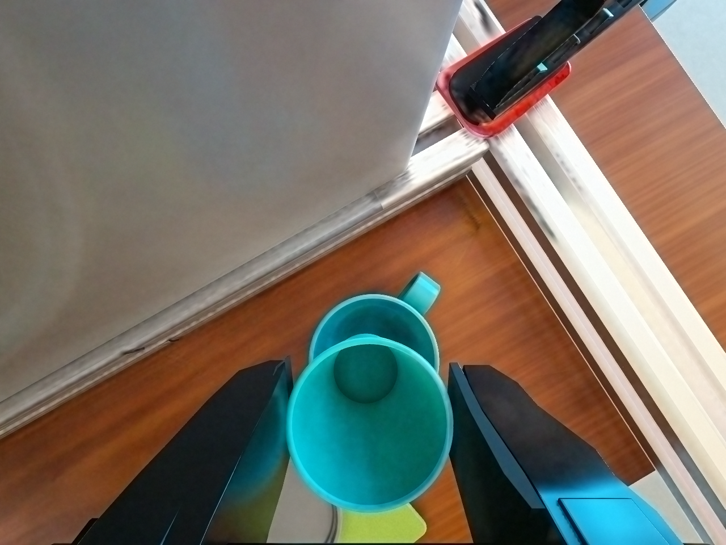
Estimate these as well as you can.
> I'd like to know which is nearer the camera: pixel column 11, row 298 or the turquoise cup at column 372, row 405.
pixel column 11, row 298
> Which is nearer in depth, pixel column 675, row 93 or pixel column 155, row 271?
pixel column 155, row 271
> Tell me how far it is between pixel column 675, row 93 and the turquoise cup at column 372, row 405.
~0.26 m
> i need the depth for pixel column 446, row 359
~0.17 m
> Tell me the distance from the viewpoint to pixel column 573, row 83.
~0.18 m
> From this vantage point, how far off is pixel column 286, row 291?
~0.17 m
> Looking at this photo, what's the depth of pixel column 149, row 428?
~0.17 m
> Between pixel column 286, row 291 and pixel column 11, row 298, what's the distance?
~0.11 m
